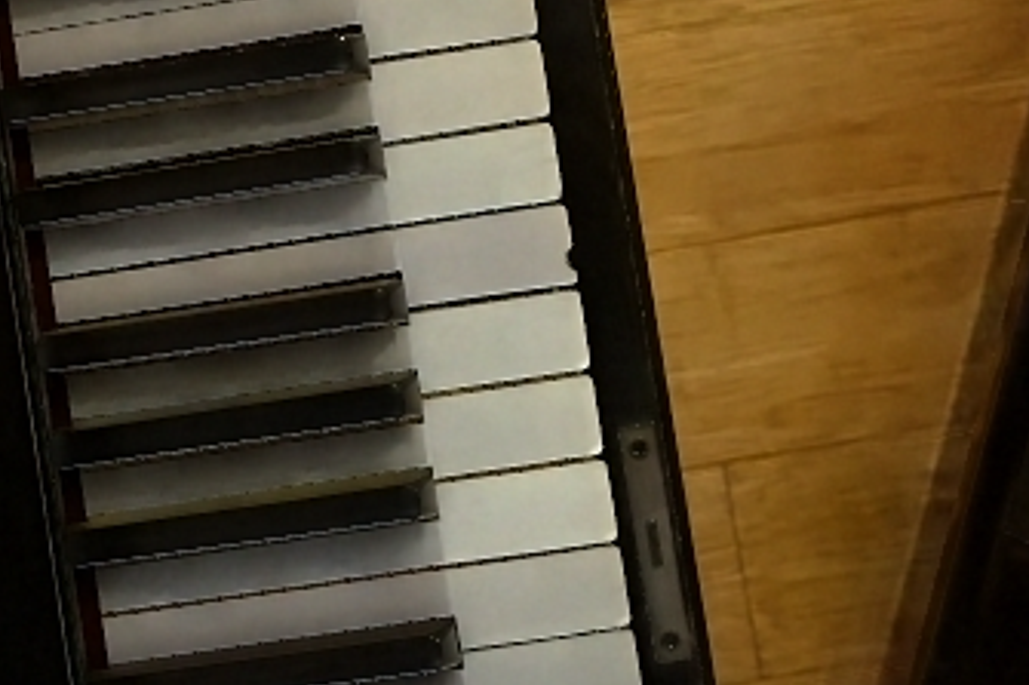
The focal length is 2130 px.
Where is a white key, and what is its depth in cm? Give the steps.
Location: (459, 354)
Edges: (67, 402), (583, 328)
Size in pixels = √((583 - 67)² + (402 - 328)²) = 521 px
True size ≈ 14.5 cm
Depth = focal length × true size / size in pixels = 2130 × 14.5 / 521 = 59.3 cm
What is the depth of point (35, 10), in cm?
60.2
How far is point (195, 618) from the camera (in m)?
0.594
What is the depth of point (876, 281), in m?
1.341
